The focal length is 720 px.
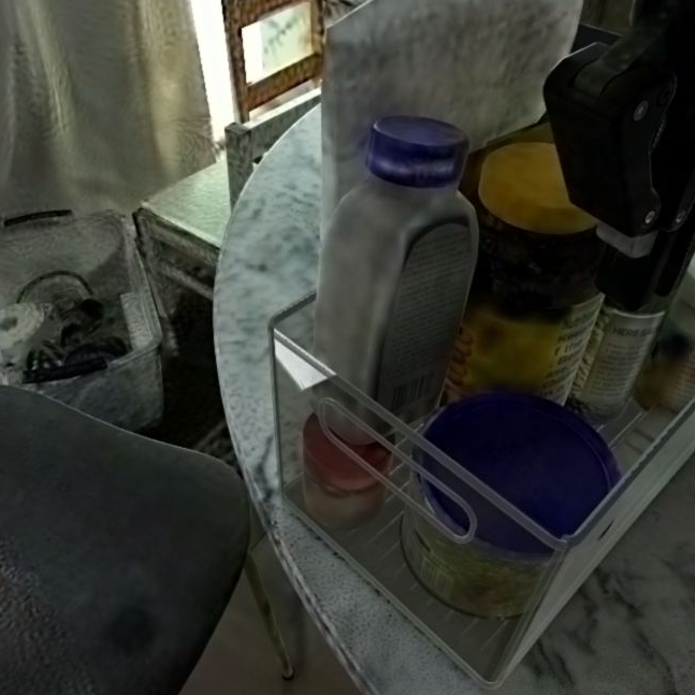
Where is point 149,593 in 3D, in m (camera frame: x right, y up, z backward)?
(-0.177, -0.220, -0.639)

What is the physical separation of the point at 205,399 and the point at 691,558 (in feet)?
3.775

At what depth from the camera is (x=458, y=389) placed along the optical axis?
369 mm

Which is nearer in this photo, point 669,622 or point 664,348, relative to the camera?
point 669,622

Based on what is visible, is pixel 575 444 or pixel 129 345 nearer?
pixel 575 444

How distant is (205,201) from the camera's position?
143.4cm

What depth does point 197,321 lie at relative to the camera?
1590 mm

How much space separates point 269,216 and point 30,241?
41.40 inches

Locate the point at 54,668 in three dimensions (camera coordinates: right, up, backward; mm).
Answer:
(-250, -274, -605)

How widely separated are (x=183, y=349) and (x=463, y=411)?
4.099 ft

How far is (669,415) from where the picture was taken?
0.411 meters

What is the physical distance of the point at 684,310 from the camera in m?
0.380

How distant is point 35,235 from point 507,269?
135.7cm

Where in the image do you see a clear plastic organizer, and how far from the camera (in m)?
(464, 603), 0.293 m

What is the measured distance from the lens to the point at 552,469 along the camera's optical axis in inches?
12.50

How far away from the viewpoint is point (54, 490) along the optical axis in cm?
73.1

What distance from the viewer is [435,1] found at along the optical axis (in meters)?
0.295

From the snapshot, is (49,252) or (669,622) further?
(49,252)
